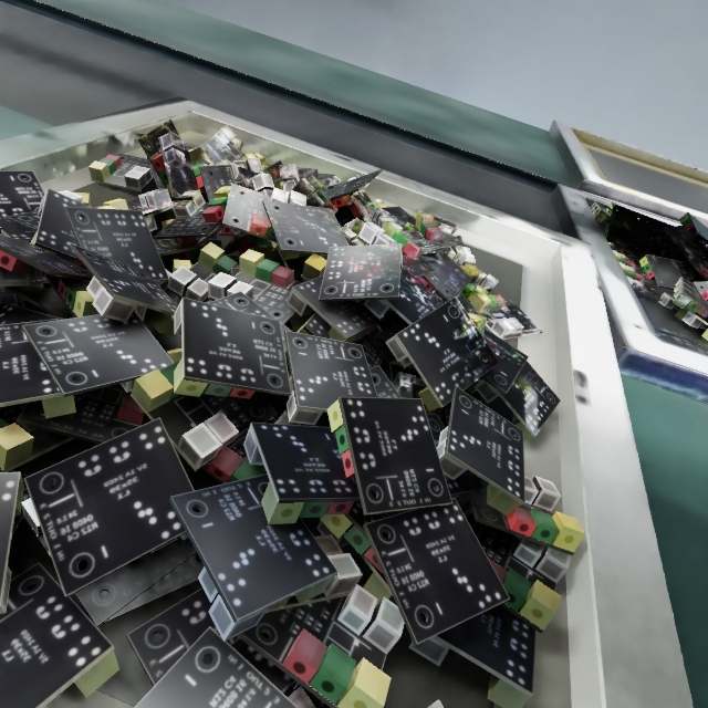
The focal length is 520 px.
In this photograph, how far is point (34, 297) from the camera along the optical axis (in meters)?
0.208

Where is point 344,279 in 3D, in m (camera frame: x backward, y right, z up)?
(-0.234, -0.004, 0.034)

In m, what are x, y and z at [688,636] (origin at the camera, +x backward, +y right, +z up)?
(-0.191, 0.124, -0.105)

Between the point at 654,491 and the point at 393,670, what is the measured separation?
16.7 cm

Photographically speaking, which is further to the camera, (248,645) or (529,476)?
(529,476)

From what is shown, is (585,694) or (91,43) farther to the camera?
(91,43)

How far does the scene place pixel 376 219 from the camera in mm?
349

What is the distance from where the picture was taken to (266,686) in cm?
13.0

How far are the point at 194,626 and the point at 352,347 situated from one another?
0.118 meters

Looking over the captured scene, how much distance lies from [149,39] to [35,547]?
80.6 centimetres

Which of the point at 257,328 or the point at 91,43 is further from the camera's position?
the point at 91,43

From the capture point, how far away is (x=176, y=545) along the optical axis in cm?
16.0

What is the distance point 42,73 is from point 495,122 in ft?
2.327

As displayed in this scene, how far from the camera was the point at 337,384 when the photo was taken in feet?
0.652

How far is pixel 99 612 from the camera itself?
0.464 ft

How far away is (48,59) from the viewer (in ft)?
1.966

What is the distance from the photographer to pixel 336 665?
132 mm
